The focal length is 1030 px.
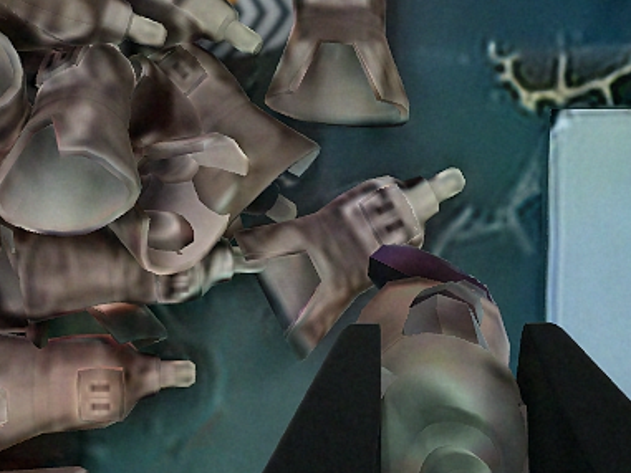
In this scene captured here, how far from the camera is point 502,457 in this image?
0.267ft

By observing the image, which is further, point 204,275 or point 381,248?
point 204,275

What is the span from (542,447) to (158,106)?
0.14m

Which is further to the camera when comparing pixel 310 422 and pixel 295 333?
pixel 295 333

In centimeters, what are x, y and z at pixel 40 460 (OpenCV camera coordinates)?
(-6.0, 4.9, 22.8)

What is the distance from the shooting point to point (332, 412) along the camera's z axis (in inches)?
2.80

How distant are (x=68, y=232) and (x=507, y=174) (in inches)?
3.71

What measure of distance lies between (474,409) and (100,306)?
0.14m

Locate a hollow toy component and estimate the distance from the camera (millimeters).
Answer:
(138,222), 196 millimeters

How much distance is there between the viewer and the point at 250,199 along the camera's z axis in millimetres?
210

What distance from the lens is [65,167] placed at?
8.08 inches

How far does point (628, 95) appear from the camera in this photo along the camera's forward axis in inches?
8.89

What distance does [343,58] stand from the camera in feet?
0.75

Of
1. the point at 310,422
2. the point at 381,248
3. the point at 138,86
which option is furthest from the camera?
the point at 138,86

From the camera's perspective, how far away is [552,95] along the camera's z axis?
227mm

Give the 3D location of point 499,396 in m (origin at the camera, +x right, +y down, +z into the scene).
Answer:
(0.015, 0.013, 0.086)

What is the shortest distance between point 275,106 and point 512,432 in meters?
0.14

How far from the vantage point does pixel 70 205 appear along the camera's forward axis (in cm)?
20.1
